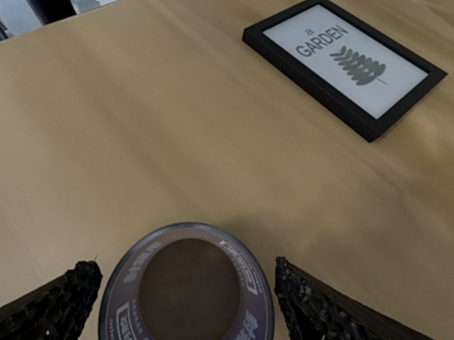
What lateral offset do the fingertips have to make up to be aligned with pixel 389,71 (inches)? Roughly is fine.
Right 10 inches
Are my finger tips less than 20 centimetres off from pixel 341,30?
Nope
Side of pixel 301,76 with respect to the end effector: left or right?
Right
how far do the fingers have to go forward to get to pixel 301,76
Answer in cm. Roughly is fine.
About 17 centimetres
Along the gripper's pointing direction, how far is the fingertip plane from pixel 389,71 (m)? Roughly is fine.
About 0.18 metres
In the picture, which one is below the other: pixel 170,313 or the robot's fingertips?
Pixel 170,313
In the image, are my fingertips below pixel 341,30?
Yep
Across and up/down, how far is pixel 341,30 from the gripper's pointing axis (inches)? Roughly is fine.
Right 8 inches, then up 7 inches
